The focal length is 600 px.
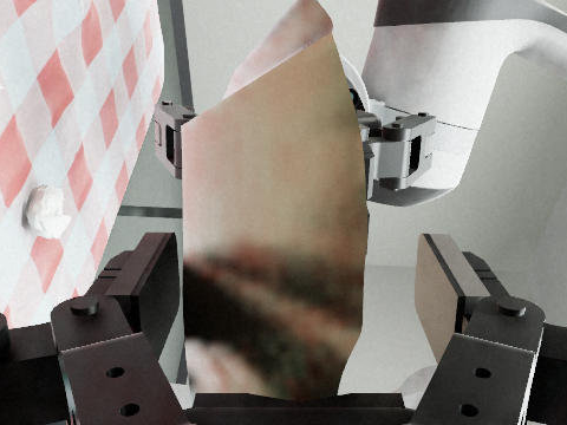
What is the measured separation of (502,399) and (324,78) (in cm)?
5.0

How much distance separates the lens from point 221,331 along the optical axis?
0.12 metres

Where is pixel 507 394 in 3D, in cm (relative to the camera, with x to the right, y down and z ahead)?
(3.0, 2.4, 7.8)

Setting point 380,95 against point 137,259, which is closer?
point 137,259

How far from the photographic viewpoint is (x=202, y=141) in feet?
0.38

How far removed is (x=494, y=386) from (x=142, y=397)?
4.7cm

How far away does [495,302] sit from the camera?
0.11m

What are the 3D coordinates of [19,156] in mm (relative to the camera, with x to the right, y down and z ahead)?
(-161, -34, 372)

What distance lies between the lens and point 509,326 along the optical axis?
4.11 inches

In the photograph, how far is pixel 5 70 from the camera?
0.35m

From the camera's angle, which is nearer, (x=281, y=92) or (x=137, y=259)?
(x=281, y=92)

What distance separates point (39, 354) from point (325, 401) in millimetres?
52

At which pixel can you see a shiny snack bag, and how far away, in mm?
[249,222], 110 mm

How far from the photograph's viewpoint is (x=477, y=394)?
0.08 m

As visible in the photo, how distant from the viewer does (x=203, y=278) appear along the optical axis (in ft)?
0.40

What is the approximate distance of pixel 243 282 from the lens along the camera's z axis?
113 mm

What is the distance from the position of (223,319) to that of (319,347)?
0.03 meters

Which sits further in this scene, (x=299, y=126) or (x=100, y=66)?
(x=100, y=66)
